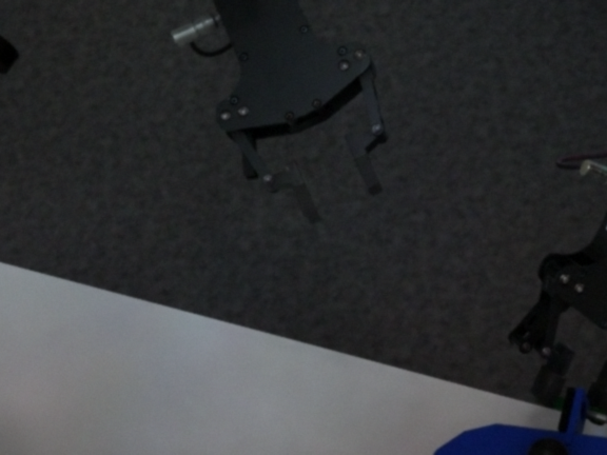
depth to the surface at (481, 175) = 227 centimetres
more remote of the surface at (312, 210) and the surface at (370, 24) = the surface at (370, 24)
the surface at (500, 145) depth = 229 centimetres
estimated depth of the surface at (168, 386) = 136 centimetres
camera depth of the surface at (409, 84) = 236 centimetres
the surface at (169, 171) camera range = 240 centimetres
